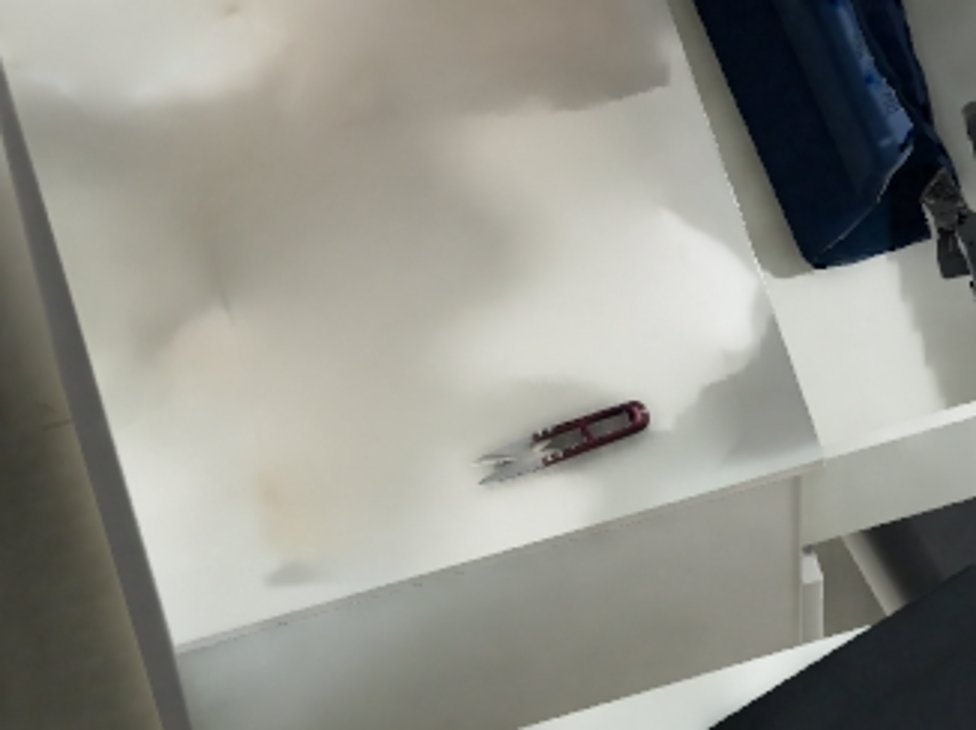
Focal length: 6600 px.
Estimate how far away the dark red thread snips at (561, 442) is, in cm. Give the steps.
Physical size: about 9.5 cm
Endpoints: (509, 460), (649, 413)
Size in pixels = sqrt((649 - 509)^2 + (460 - 413)^2) = 148 px
Distance = focal length * physical size / size in pixels = 6600 * 9.5 / 148 = 423.6 cm
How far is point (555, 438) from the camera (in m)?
4.278
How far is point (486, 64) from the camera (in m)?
4.405
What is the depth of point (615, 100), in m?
4.393
